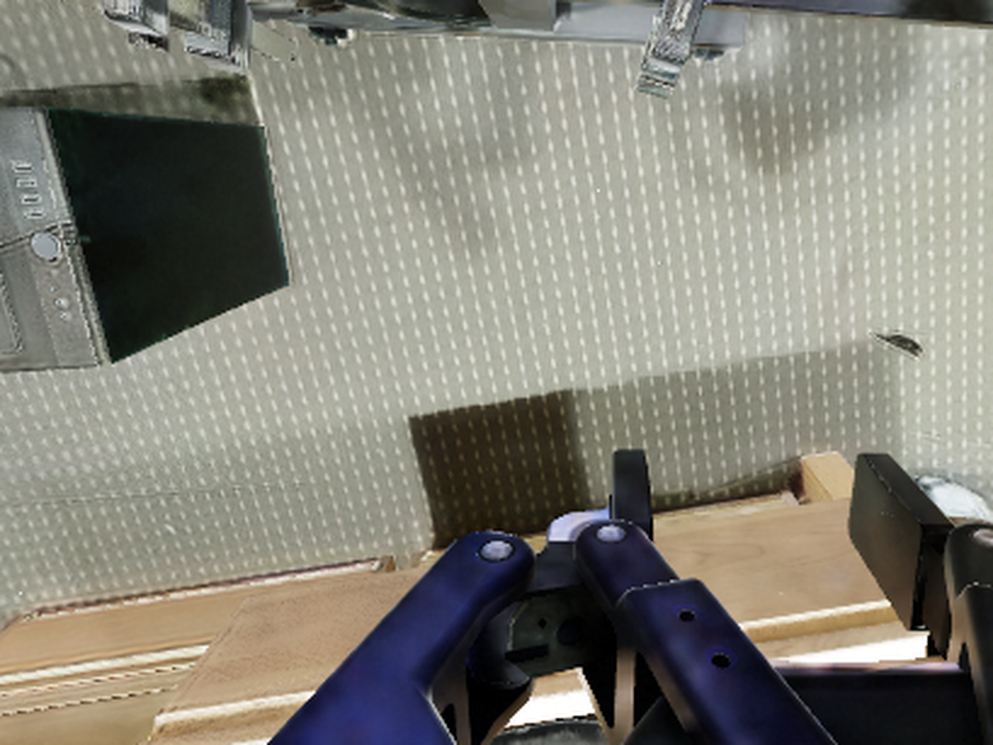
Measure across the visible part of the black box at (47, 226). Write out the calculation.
Actual size: about 23.5 cm
Edge pixels: (40, 106), (56, 368)
Apparent size = sqrt((56 - 40)^2 + (368 - 106)^2) = 262 px
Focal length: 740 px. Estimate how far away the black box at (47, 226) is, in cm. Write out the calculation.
Distance from the camera = focal length * actual size / apparent size = 740 * 23.5 / 262 = 66.4 cm
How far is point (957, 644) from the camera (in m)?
0.103
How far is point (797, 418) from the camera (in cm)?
122.6
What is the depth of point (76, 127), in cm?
67.4
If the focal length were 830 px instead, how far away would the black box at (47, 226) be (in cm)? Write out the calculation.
Distance from the camera = focal length * actual size / apparent size = 830 * 23.5 / 262 = 74.4 cm
